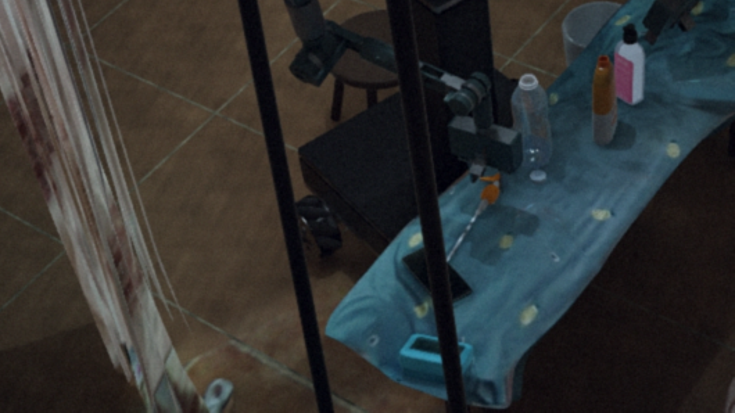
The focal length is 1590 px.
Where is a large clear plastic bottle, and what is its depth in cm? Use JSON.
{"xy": [535, 103], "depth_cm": 337.0}
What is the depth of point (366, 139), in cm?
392.3
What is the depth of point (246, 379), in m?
3.786
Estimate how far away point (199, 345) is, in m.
3.883
